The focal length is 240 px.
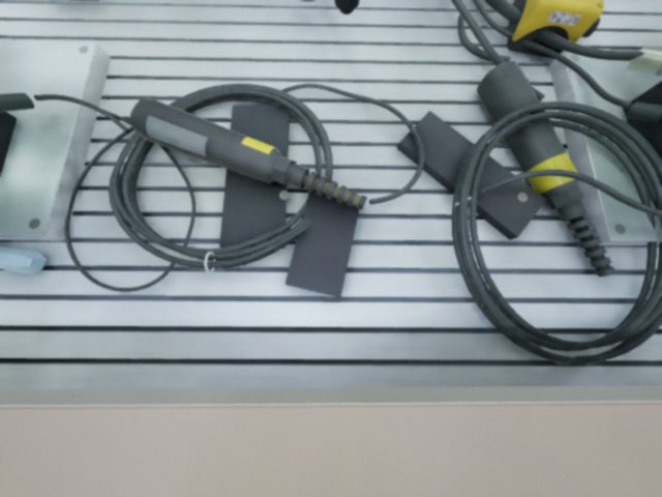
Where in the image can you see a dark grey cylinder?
(568,199)

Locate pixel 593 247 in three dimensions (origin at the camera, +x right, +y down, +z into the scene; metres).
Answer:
(0.269, -0.001, 0.250)

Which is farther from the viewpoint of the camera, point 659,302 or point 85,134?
point 85,134

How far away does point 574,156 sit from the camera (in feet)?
0.939

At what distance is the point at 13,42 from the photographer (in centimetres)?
29.4

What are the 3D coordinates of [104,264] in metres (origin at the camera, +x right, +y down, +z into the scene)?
(-0.240, 0.017, 0.258)

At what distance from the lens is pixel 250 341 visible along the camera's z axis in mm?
243

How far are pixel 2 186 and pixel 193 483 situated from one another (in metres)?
0.367

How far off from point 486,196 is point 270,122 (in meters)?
0.257

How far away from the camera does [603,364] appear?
0.247 meters

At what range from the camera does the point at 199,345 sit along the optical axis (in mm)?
242

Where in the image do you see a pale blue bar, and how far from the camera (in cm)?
[23, 263], 23.8 cm

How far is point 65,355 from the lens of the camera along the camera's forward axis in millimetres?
238

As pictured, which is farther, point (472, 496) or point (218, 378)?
point (218, 378)

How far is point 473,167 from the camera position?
0.238 m

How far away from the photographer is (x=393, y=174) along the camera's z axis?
0.285 m

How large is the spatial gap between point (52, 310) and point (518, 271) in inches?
19.37

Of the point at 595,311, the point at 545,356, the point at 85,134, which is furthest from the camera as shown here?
the point at 85,134
